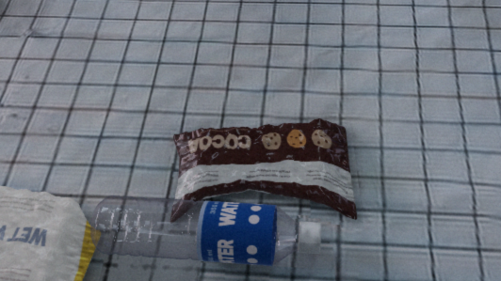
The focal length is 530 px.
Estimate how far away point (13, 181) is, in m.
0.604
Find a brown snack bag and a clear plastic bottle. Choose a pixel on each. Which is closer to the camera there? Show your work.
Brown snack bag: at (240, 167), depth ≈ 58.2 cm
Clear plastic bottle: at (140, 228), depth ≈ 50.8 cm
Comparison: 50.8 < 58.2
Answer: clear plastic bottle
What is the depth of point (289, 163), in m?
0.582
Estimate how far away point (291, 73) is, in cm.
67.0
